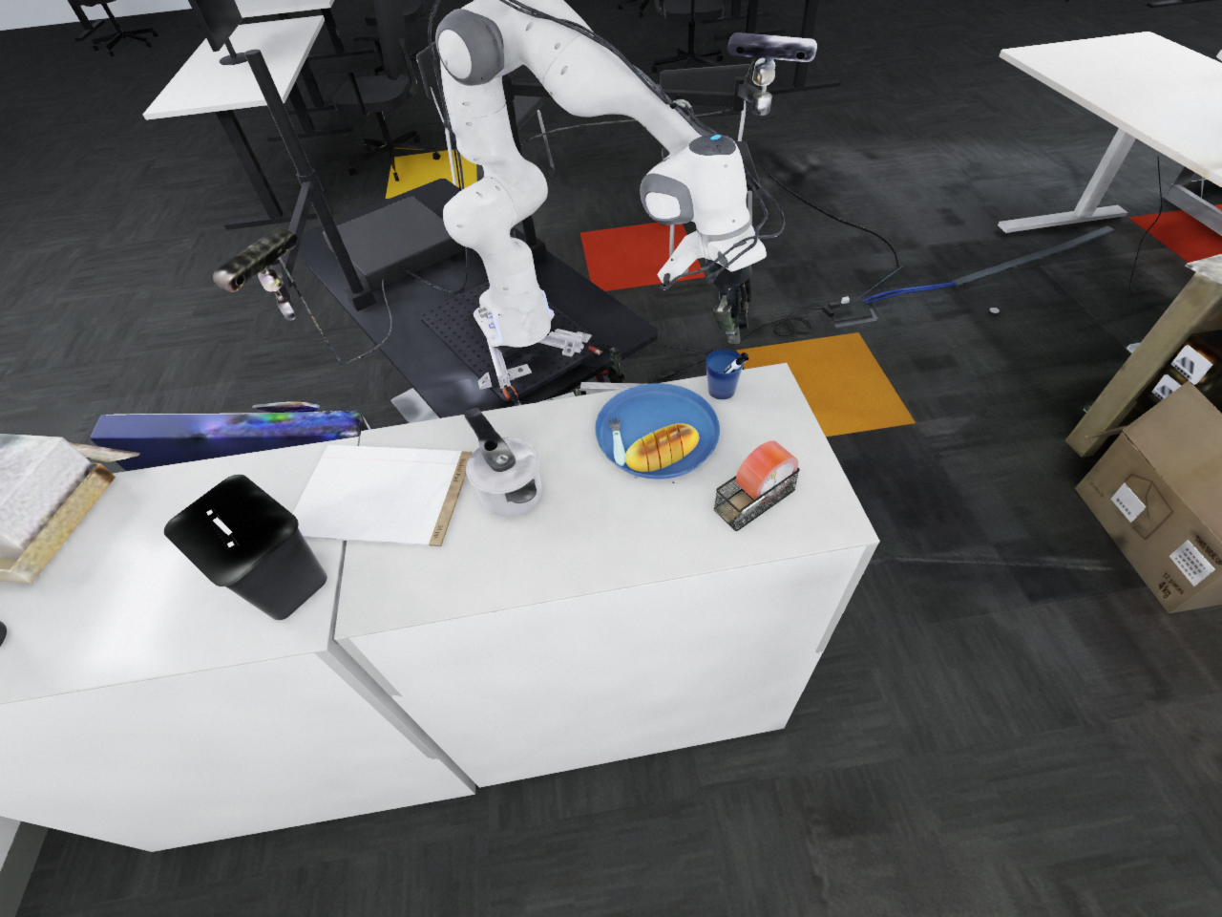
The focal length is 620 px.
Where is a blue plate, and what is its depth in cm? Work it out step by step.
Position in the image: (659, 406)
Endpoints: (595, 431), (719, 431)
Span in pixels = 719 − 595 = 124 px
Physical span ≈ 24.7 cm
Distance = focal length × physical span ÷ span in pixels = 620 × 24.7 ÷ 124 = 123.5 cm
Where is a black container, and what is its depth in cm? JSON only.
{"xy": [281, 591], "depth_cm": 98.9}
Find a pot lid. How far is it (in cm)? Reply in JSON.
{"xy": [504, 465], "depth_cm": 107.4}
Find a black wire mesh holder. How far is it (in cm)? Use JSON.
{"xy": [733, 523], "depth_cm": 107.8}
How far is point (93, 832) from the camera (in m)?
1.539
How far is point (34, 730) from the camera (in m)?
1.058
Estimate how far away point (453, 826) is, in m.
1.752
